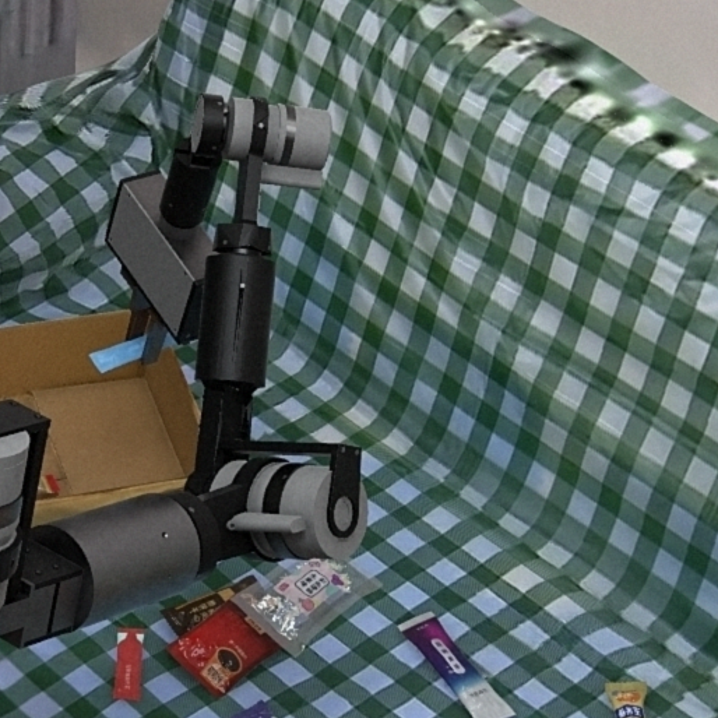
Input: Along the viewing direction, how far away is the yellow wrapped snack @ (x=632, y=696) (m)?
Output: 2.3
Input: The large red drink packet @ (x=232, y=658) to the yellow wrapped snack @ (x=632, y=696), how far (m)?
Output: 0.4
Input: Guess how far the large red drink packet @ (x=232, y=658) is from the lens. (in m)
Output: 2.3
Input: how far away is the surface at (x=81, y=337) from the camera in this shot
(in m)
Output: 2.5
Input: farther from camera: the surface at (x=254, y=246) or the surface at (x=118, y=436)?
Output: surface at (x=118, y=436)
Input: Which of the surface at (x=204, y=601) and the surface at (x=46, y=576) is at the front, depth-wise?
Output: surface at (x=46, y=576)
Input: Would you say the surface at (x=189, y=281) sits under 1 meter away from the camera? True or false?
Output: false
Input: Please report the distance between the lens and the surface at (x=256, y=204). (in m)
Output: 2.1
